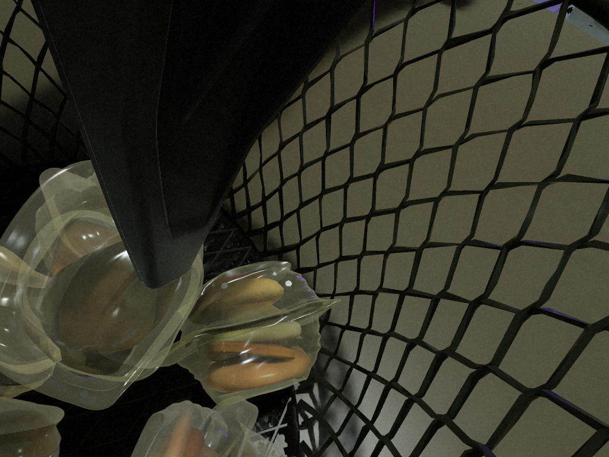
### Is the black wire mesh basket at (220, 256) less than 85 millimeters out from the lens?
no

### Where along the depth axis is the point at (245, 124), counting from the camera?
~69 millimeters

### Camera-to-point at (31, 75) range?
~192 millimeters

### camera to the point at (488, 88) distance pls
~249 millimeters

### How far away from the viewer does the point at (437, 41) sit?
~275 millimeters

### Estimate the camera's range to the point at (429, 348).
~79 millimeters

